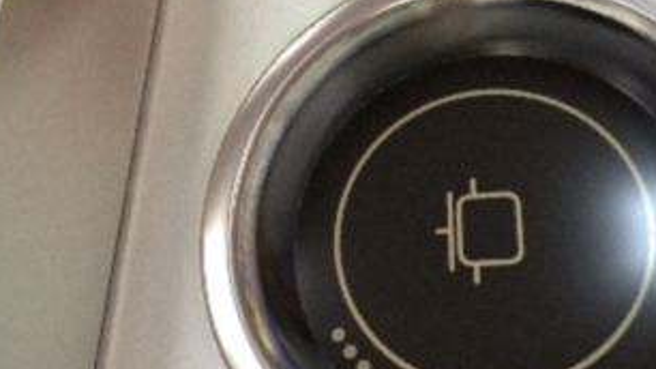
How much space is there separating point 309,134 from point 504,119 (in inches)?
3.75

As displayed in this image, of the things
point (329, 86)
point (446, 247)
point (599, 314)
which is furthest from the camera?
point (329, 86)

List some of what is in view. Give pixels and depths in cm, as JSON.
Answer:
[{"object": "black burner", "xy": [507, 249], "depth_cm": 27.0}]

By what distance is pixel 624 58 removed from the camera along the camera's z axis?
0.267 metres

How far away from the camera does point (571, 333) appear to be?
24.9cm

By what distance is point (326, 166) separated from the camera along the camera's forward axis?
0.314 metres

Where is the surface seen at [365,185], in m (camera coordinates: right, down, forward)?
(0.018, 0.001, 0.304)

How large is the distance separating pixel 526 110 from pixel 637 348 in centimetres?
11.8

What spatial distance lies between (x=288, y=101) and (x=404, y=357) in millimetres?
126

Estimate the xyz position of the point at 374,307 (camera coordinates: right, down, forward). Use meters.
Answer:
(0.021, 0.056, 0.280)

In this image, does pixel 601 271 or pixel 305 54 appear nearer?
pixel 601 271

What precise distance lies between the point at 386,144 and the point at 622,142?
0.362 ft

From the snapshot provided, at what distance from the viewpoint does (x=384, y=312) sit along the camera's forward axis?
0.277 m

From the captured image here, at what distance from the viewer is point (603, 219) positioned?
262 millimetres

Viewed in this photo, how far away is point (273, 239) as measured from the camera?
0.291 meters

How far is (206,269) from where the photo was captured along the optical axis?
0.867 feet

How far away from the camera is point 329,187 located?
12.18 inches

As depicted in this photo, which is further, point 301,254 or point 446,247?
point 301,254
